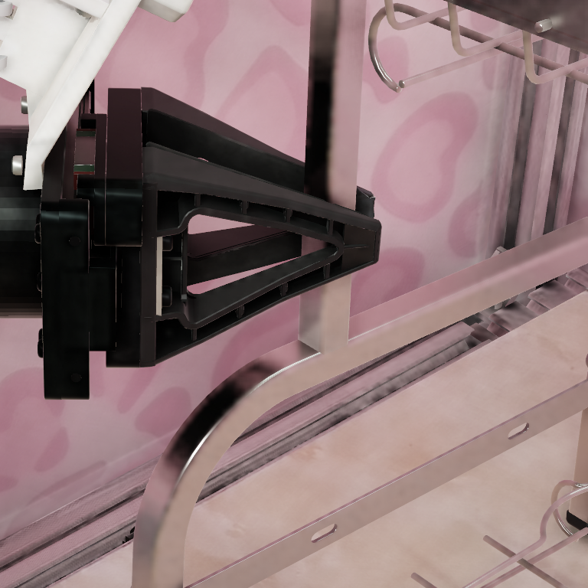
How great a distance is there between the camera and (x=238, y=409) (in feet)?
1.69

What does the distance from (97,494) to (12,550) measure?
51 millimetres

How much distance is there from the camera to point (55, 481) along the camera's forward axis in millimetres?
773

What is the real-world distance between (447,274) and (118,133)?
437 millimetres

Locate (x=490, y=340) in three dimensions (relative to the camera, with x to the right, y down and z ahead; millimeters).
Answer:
(99, 23, 837)

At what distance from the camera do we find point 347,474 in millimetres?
729

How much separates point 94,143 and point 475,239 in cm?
44.7

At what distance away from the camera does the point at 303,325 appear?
1.752ft

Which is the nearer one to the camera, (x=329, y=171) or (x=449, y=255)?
(x=329, y=171)

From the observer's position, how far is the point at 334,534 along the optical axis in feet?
1.88

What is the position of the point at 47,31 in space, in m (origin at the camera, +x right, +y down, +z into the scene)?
(-0.070, -0.075, 0.472)

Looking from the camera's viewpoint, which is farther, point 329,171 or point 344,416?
point 344,416

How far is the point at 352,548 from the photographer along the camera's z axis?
0.69m

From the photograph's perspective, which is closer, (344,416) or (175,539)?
(175,539)

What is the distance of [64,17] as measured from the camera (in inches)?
18.54

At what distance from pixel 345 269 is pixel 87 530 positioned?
0.841 feet

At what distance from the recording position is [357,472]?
73.0 centimetres
